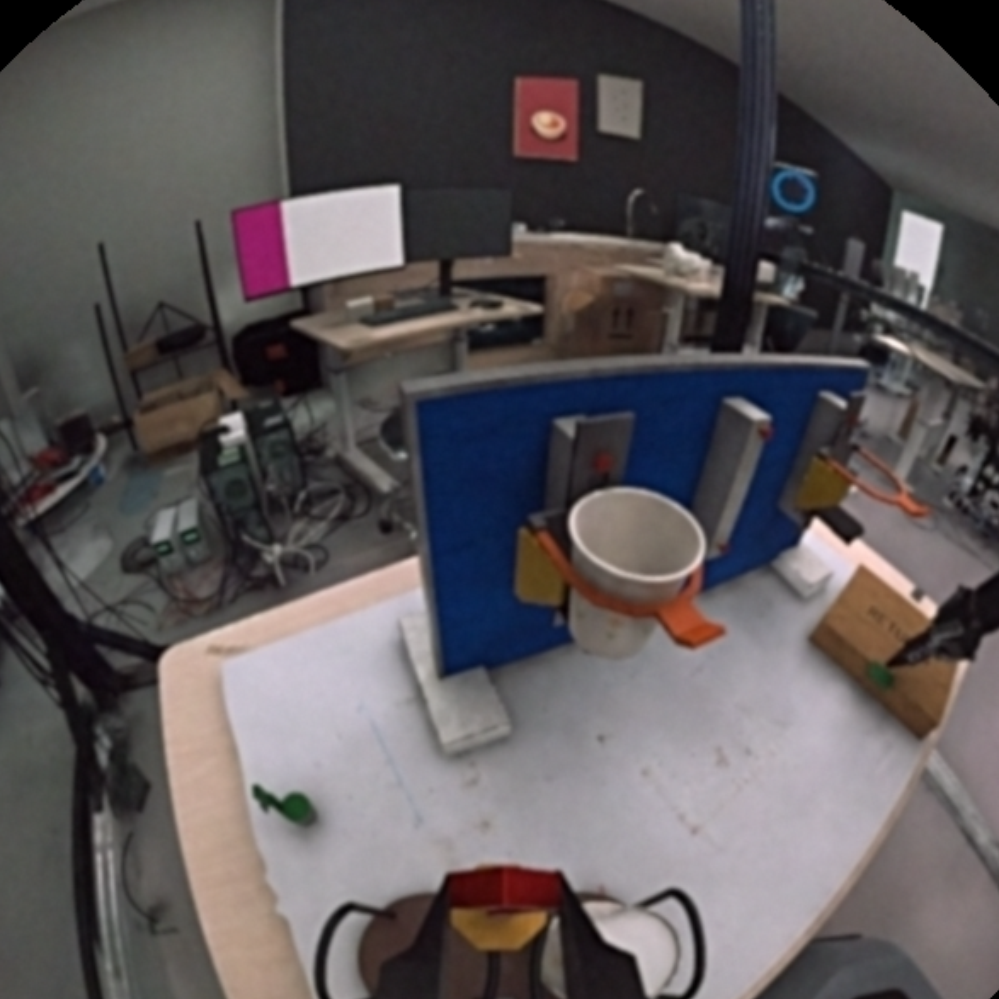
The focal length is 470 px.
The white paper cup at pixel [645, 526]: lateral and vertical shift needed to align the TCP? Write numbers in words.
ninety-one millimetres right, then sixty-three millimetres up
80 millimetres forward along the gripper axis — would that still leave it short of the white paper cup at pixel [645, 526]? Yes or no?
yes
